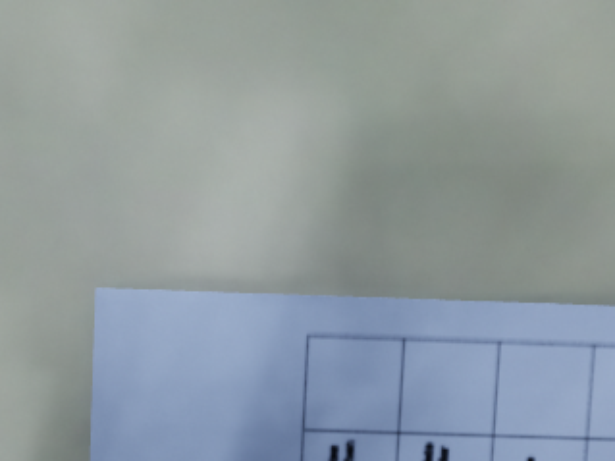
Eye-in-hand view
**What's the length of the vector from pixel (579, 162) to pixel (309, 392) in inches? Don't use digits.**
two inches

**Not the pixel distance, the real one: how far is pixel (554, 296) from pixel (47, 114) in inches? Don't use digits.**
four inches

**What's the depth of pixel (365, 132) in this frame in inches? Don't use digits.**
six inches

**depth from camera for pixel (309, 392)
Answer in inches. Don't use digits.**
six inches

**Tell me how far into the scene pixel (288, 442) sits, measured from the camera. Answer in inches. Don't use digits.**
six inches

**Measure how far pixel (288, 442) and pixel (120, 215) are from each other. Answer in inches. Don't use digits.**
two inches

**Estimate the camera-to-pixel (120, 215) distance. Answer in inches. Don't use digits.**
six inches

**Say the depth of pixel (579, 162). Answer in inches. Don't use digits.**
seven inches

